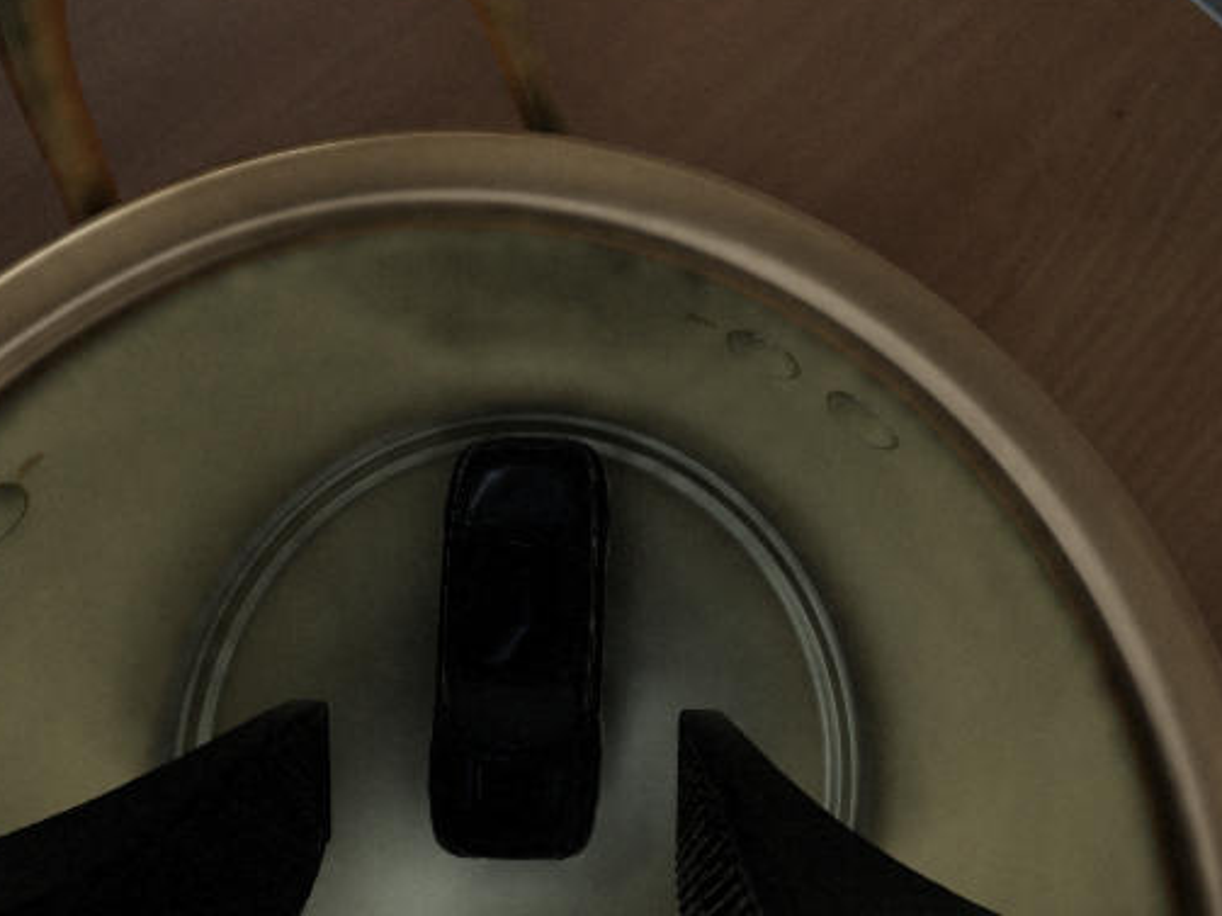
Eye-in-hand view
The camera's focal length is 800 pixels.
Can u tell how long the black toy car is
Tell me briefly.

Around 6.7 centimetres, longest side.

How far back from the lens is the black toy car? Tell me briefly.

Somewhere near 12.3 centimetres.

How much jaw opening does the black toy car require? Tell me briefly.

Close to 2.7 centimetres.

